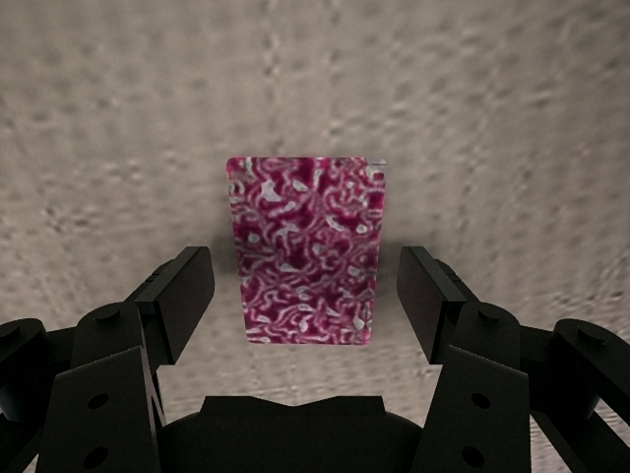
Which is nearest the camera out of point (160, 278) and the pink patterned cards at (333, 213)?

The closer one is point (160, 278).

How much distance separates the camera from point (476, 223)? (Unit: inches)

Around 4.6 inches.

Of point (540, 203) and point (44, 61), is the latter farther from the camera? Reply YES or NO.

NO

Range to point (262, 27)? (Unit: inches)

Depth: 3.5 inches.

What is the depth value of point (618, 317)? (Unit: inches)

Looks like 5.3 inches.

Give the depth of point (9, 260) relative to the camera. (Unit: inches)

That's 4.8 inches.

what is distance between the pink patterned cards at (333, 213) and point (262, 27)
(Unit: inches)

That's roughly 2.5 inches.

